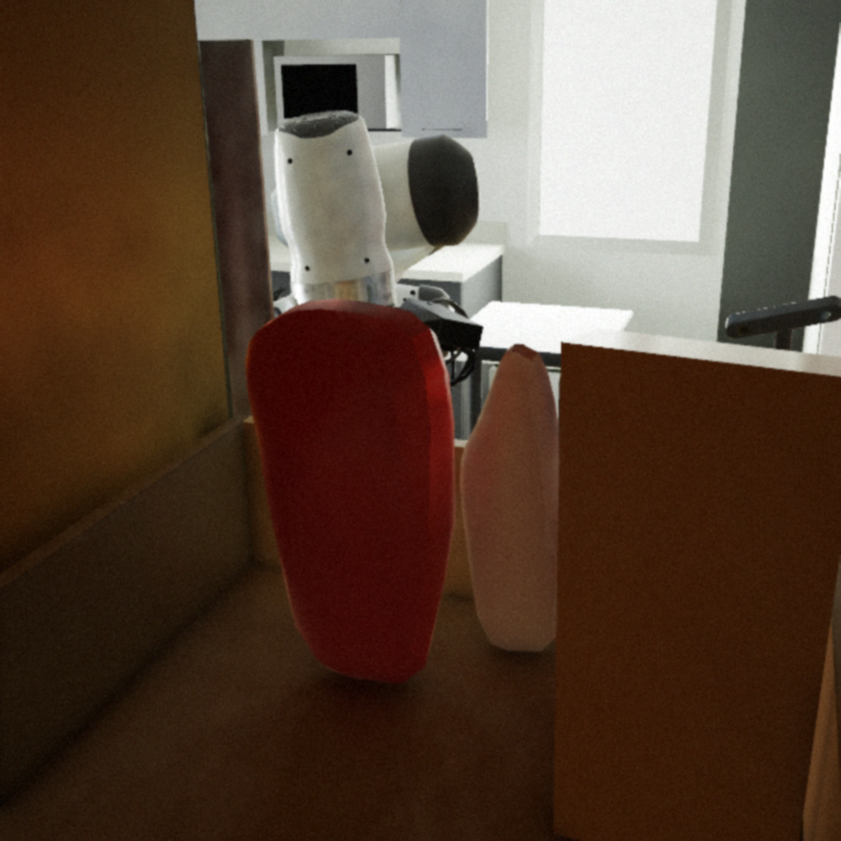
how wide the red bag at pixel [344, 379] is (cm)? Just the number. 8.1
